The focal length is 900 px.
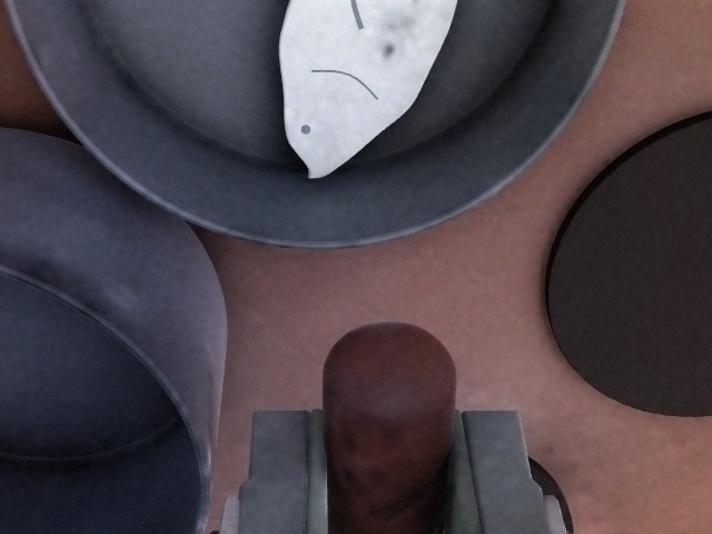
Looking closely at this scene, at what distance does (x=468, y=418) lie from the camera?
14.2cm

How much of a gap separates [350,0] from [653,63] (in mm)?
80

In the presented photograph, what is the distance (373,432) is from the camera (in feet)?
0.413

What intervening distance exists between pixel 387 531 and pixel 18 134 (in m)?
0.139

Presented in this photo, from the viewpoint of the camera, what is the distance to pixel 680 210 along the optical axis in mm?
239

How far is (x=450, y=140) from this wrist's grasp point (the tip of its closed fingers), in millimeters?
95

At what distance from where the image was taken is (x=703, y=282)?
250 mm

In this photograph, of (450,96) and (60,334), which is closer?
(450,96)

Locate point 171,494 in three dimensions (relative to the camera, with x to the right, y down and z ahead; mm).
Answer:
(-49, 61, 241)

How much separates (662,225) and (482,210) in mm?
48

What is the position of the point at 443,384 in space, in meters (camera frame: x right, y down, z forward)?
(0.012, 0.017, 0.127)

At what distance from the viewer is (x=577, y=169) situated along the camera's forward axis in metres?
0.237

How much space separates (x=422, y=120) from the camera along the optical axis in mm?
222

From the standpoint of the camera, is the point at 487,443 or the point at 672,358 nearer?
the point at 487,443

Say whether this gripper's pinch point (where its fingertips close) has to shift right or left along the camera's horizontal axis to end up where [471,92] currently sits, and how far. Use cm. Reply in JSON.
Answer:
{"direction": "right", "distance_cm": 2.3}

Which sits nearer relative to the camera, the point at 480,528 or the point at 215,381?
the point at 480,528

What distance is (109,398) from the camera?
0.265 metres

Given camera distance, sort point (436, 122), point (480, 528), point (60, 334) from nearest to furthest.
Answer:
point (480, 528) < point (436, 122) < point (60, 334)

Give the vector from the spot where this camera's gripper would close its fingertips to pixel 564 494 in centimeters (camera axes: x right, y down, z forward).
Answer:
(6.4, 4.5, 14.8)

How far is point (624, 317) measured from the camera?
0.256m

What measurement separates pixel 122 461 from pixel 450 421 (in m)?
0.167

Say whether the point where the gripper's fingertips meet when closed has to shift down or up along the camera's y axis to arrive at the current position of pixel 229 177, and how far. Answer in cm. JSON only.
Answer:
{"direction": "up", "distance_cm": 5.1}

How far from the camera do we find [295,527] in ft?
0.402

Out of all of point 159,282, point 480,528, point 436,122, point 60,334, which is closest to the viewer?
point 480,528

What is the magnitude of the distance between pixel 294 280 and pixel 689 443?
0.138 meters

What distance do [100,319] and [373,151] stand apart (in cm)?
8.5

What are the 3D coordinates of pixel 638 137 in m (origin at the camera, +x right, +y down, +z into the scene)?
(0.073, -0.033, 0.232)
